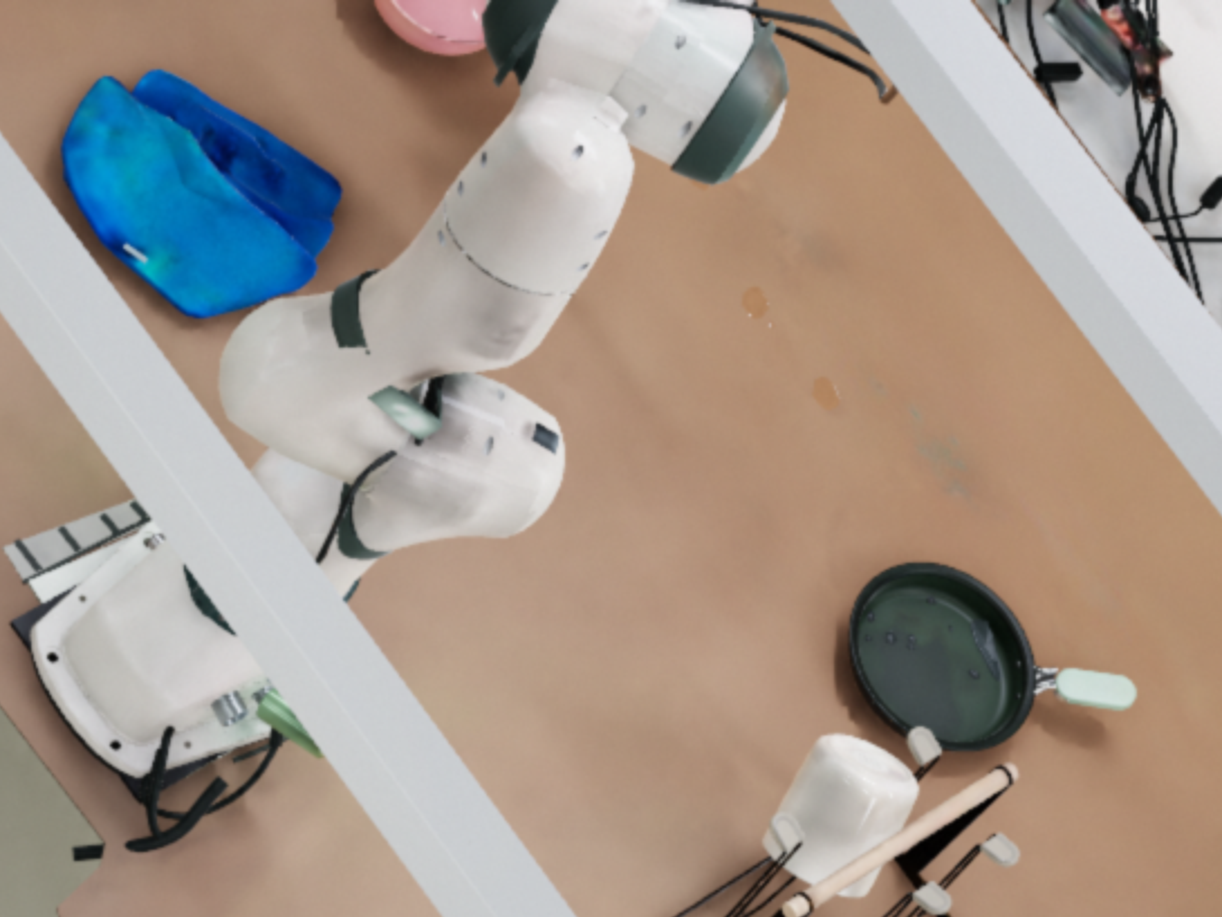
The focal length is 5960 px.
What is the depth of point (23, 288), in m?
3.024
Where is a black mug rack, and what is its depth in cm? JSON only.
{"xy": [931, 841], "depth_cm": 458.1}
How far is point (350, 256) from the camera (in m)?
4.665
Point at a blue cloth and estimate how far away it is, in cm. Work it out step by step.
Location: (256, 205)
Endpoints: (71, 119), (311, 279)
Apparent size = sqrt((311 - 71)^2 + (279 - 119)^2) = 288 px
Actual size ≈ 22.1 cm
Depth = focal length * actual size / apparent size = 5960 * 22.1 / 288 = 457.3 cm
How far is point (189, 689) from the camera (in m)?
4.327
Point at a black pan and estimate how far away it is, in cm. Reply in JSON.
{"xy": [963, 684], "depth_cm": 472.6}
